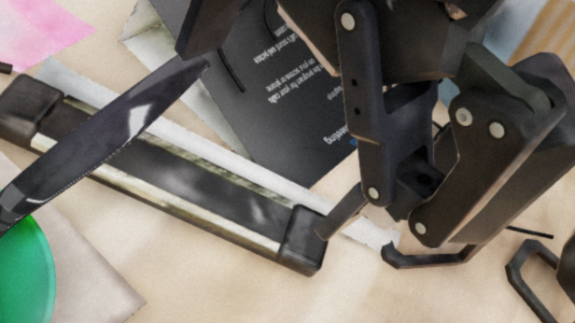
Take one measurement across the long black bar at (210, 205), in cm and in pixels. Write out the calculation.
True size: about 4.1 cm
Edge pixels: (200, 228), (227, 169)
Size in the image = sqrt((227 - 200)^2 + (228 - 169)^2) = 65 px
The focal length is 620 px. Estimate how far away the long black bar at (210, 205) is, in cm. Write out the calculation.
Depth = focal length * true size / size in the image = 620 * 4.1 / 65 = 39.1 cm
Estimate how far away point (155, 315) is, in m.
0.340
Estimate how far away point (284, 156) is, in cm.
43.7
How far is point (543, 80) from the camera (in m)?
0.172
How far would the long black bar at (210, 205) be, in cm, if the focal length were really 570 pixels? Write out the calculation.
Depth = focal length * true size / size in the image = 570 * 4.1 / 65 = 36.0 cm
